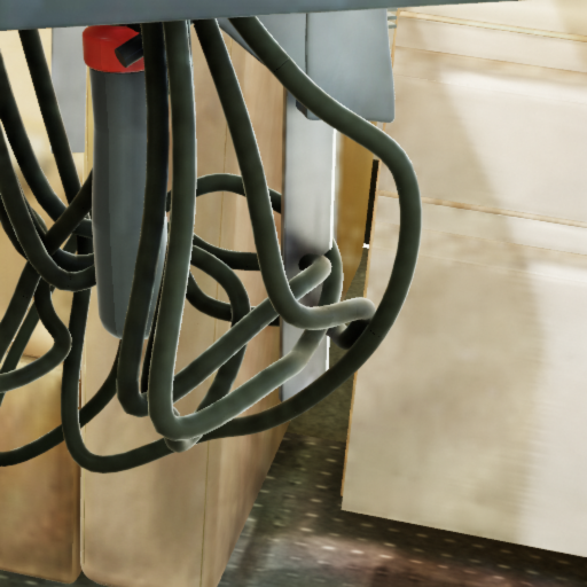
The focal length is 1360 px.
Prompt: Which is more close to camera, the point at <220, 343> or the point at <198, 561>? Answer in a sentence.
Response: Of the point at <220, 343> and the point at <198, 561>, the one in front from the camera's view is the point at <220, 343>.

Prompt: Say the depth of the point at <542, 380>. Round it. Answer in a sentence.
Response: The estimated depth of the point at <542, 380> from the camera is 43 in.

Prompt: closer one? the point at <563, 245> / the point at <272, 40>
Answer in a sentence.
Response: The nearer to the camera, of the point at <563, 245> and the point at <272, 40>, is the point at <272, 40>.

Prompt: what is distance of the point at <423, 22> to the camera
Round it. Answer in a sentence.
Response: The distance from the camera to the point at <423, 22> is 39 in.

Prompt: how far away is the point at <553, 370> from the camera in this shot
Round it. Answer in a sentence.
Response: The point at <553, 370> has a depth from the camera of 43 in.

